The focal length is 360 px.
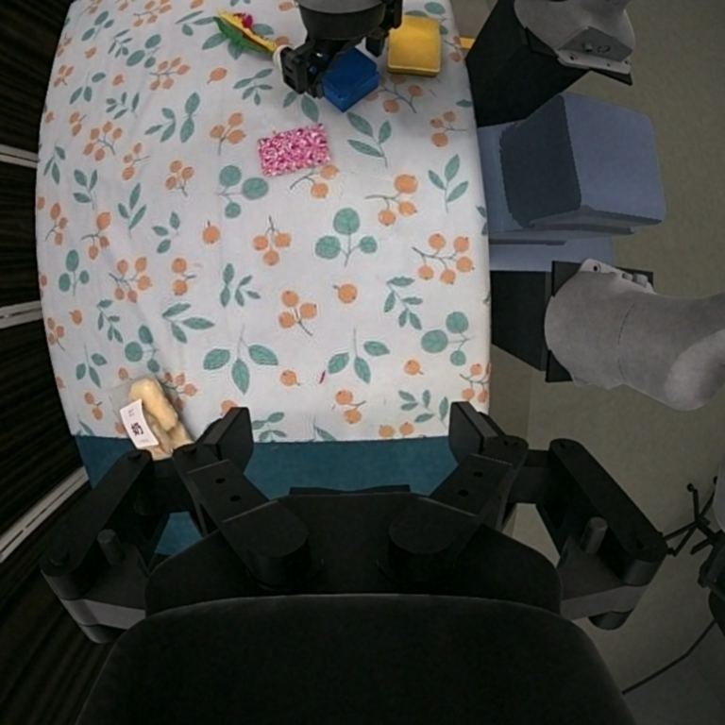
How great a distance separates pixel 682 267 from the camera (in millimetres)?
1129

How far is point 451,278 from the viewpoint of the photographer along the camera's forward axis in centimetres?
42.4

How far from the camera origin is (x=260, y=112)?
363mm

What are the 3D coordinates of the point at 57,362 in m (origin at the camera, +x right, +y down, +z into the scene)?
(-0.506, 0.001, 0.436)

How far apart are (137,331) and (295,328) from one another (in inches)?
9.21

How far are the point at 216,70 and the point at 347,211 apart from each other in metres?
0.291

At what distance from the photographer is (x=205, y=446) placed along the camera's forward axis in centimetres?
10.4

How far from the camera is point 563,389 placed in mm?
1253

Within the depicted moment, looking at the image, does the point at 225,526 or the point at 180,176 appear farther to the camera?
the point at 180,176

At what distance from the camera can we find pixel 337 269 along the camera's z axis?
41.8cm

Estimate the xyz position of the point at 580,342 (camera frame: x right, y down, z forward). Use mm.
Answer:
(265, -25, 377)

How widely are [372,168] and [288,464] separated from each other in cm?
41.1

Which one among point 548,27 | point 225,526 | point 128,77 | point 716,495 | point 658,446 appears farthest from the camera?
point 658,446

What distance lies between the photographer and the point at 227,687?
17 millimetres

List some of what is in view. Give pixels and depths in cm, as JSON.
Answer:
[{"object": "yellow sponge", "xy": [423, 56], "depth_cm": 32.5}, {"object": "feather toy", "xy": [275, 51], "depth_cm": 31.1}]

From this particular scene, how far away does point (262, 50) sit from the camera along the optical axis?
320mm

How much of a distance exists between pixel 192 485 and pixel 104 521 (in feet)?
0.083

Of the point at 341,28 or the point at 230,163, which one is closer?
the point at 341,28
